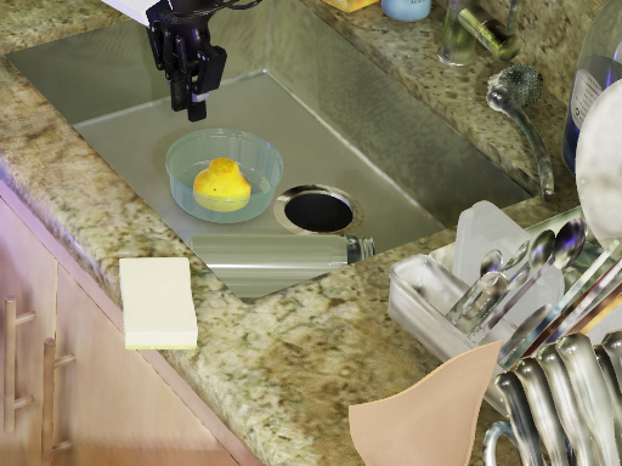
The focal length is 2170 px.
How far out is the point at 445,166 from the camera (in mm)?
2478

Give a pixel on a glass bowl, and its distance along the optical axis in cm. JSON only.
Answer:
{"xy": [252, 147], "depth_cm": 255.3}

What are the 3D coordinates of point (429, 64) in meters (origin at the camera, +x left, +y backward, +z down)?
(-0.137, -2.511, -0.195)

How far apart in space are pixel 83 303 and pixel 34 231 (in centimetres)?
11.0

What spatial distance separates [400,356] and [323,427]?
132mm

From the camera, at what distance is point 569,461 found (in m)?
1.78

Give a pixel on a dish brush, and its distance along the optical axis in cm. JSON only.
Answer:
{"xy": [522, 85], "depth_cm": 240.5}

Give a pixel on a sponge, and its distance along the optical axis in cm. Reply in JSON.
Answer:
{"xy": [163, 320], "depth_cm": 207.0}

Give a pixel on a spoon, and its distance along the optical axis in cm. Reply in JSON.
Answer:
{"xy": [463, 320], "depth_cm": 200.4}

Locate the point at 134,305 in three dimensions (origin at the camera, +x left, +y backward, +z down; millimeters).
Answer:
(170, -2084, 69)

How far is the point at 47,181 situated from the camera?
2264mm

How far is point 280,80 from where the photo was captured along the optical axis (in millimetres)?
2724

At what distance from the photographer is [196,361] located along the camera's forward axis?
6.776 ft

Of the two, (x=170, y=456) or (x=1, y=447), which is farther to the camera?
(x=1, y=447)

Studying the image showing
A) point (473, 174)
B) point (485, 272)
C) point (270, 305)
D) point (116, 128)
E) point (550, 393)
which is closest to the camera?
point (550, 393)

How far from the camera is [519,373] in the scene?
1679 mm

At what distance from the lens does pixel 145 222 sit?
2.23 m

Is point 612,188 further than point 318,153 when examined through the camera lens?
No

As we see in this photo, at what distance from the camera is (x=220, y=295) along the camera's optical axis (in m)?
2.14

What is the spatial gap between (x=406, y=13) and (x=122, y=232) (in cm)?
53.8

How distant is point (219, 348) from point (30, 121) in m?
0.41
